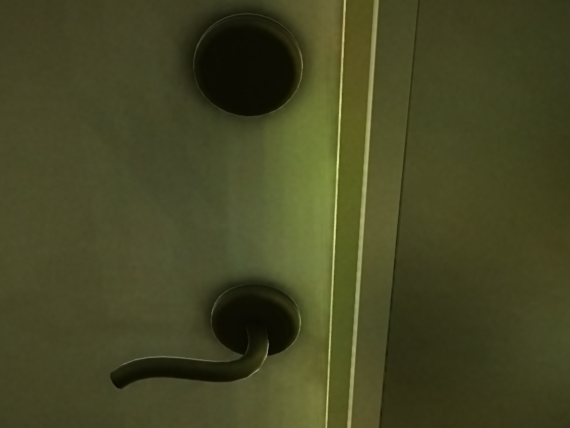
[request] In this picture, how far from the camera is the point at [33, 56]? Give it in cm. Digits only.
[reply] 57.4
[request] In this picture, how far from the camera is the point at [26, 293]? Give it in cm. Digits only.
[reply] 69.0
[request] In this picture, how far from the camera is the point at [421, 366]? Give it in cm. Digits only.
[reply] 61.0
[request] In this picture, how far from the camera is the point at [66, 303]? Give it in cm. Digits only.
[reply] 69.4
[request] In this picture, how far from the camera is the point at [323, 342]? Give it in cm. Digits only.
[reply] 70.8
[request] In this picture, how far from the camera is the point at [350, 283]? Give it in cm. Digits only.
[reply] 61.8
